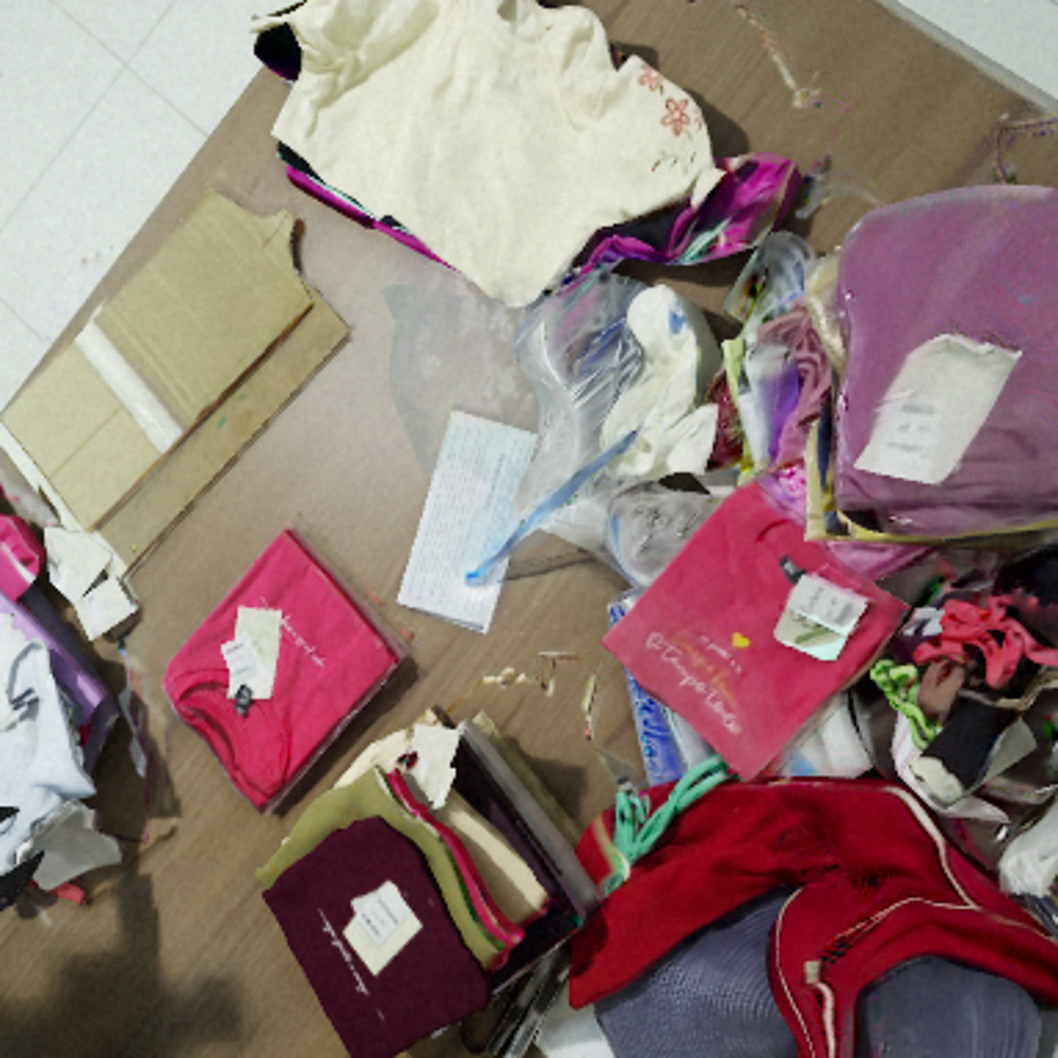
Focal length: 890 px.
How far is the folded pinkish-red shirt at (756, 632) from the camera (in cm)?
79.4
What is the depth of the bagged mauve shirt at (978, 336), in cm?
69.2
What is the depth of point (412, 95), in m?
0.963
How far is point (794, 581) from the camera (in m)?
0.787
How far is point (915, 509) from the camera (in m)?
0.685
